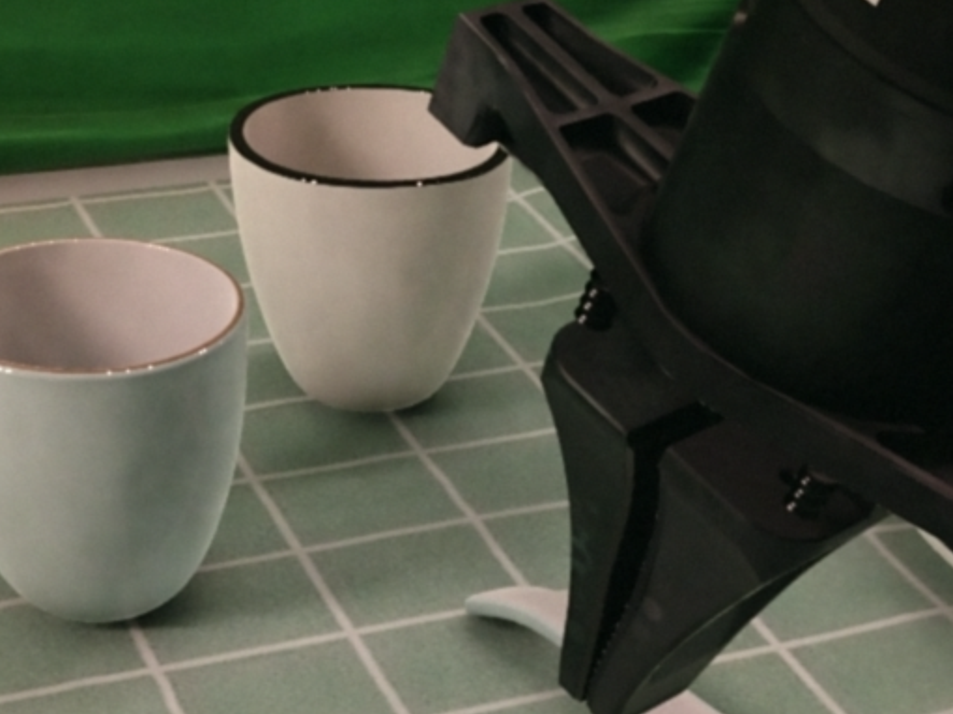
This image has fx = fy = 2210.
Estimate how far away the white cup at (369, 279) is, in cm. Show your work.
True span ~ 9.3 cm
Edge pixels: (369, 84), (369, 410)
Span in pixels = 410 - 84 = 326 px
Distance from the camera = focal length * true span / span in pixels = 2210 * 9.3 / 326 = 63.0 cm
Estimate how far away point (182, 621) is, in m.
0.525
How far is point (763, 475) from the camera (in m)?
0.318
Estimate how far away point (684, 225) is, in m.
0.300
